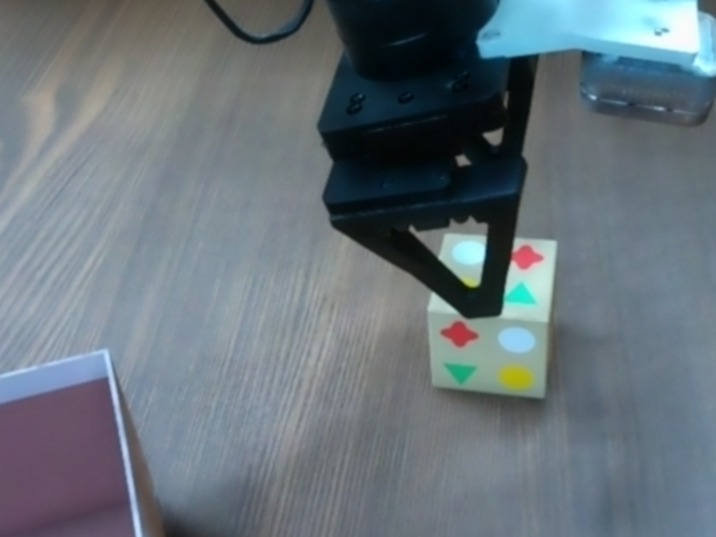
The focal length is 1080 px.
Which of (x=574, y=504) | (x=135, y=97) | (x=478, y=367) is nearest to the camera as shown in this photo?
(x=574, y=504)

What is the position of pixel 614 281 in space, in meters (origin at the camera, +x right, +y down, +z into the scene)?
(0.122, 0.006, 0.530)

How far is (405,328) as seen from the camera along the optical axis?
51.8cm

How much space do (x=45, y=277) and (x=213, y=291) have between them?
0.314ft

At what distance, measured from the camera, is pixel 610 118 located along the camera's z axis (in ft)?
2.054

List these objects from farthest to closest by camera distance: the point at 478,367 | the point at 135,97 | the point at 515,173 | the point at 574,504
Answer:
the point at 135,97
the point at 478,367
the point at 574,504
the point at 515,173

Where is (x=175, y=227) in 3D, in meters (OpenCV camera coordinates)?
(-0.101, -0.022, 0.587)

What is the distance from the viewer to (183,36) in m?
0.739

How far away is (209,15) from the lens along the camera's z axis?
75.6cm

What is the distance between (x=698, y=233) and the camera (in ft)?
1.804

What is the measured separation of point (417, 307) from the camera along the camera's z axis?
0.527m

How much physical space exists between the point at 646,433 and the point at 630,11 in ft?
0.612

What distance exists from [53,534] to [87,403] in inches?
2.86

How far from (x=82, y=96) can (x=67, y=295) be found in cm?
19.2

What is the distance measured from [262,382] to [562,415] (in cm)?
13.5

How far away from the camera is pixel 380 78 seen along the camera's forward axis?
378 mm

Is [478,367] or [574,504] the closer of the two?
[574,504]

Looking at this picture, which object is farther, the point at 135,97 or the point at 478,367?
the point at 135,97

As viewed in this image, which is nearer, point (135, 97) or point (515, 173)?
point (515, 173)

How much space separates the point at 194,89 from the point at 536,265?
306 mm

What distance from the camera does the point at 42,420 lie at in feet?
1.337

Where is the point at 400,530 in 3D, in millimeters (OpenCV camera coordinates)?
(17, 105, 437)

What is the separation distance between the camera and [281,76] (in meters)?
0.689
